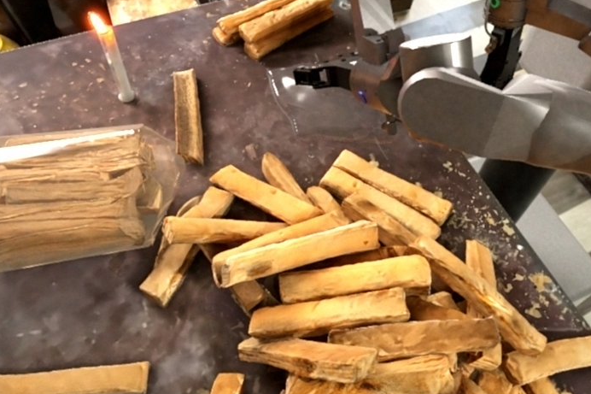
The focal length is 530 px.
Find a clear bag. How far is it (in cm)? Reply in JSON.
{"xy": [63, 194], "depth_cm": 67.0}
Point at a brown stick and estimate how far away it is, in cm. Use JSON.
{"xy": [422, 336], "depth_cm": 56.3}
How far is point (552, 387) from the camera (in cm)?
62.8
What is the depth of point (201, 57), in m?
0.928
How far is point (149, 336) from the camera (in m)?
0.656
